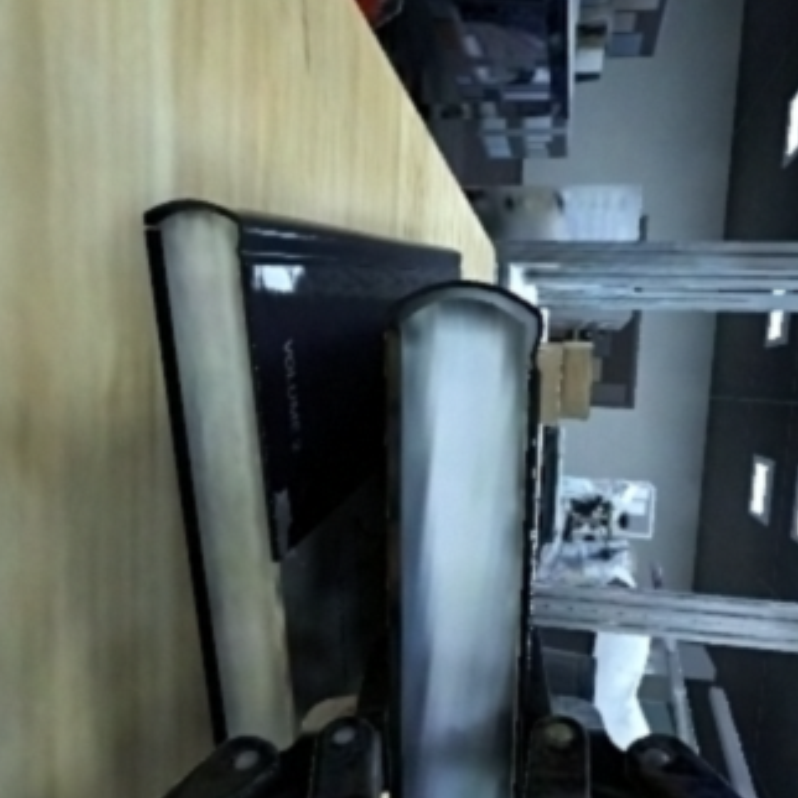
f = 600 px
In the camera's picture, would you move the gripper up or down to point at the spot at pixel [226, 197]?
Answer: up
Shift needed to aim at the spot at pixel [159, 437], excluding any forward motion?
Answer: left by 84 millimeters, then up by 58 millimeters
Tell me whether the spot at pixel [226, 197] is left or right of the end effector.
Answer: left
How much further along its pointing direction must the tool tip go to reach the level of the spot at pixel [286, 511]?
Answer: 26 millimeters
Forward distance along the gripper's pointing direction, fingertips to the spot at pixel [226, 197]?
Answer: 66 millimeters
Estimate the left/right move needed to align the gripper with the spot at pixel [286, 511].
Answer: left by 53 millimeters
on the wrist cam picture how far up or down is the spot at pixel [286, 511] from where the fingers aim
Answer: up by 32 millimeters
